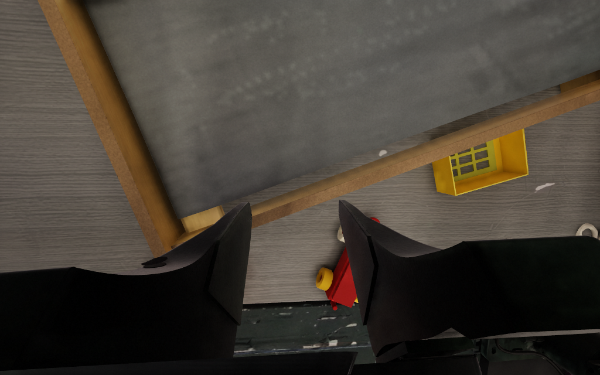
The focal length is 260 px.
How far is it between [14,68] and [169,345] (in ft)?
1.20

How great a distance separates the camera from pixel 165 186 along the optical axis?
0.717 feet

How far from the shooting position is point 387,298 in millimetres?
84

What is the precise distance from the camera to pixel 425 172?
327 mm

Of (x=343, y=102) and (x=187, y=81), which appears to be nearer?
(x=187, y=81)

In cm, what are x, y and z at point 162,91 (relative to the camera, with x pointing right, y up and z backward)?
(-11.1, 7.7, -20.7)

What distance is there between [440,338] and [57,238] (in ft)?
1.25

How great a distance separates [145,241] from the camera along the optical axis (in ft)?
0.99

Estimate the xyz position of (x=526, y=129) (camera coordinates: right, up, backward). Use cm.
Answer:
(29.4, 7.5, -33.4)

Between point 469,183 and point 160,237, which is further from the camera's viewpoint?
point 469,183

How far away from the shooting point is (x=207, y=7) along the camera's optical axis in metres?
0.21

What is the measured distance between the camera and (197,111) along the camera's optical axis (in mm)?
213

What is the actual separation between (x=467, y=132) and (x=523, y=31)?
0.10 metres

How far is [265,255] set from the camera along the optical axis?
32.0 cm

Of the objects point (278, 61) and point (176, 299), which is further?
point (278, 61)

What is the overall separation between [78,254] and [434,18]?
44.4cm

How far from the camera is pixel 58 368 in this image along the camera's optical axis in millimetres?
29
